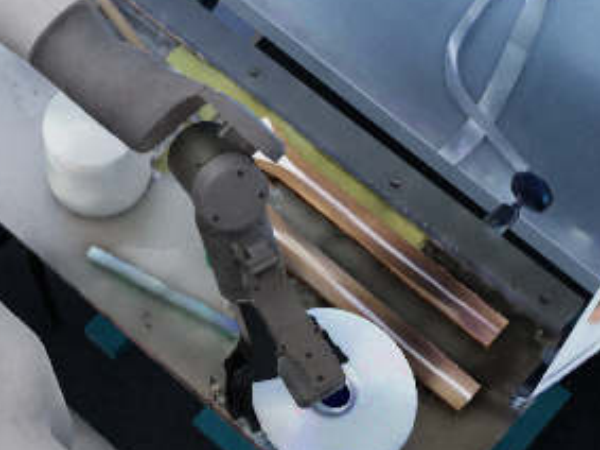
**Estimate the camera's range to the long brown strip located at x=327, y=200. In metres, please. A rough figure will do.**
Around 1.6 m.

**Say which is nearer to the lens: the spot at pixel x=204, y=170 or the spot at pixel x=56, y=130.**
The nearer one is the spot at pixel x=204, y=170.

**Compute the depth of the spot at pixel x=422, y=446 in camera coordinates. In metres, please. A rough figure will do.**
Roughly 1.5 m from the viewpoint.

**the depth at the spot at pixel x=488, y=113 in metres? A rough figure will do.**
About 1.9 m.

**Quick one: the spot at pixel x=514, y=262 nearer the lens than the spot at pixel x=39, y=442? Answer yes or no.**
No.

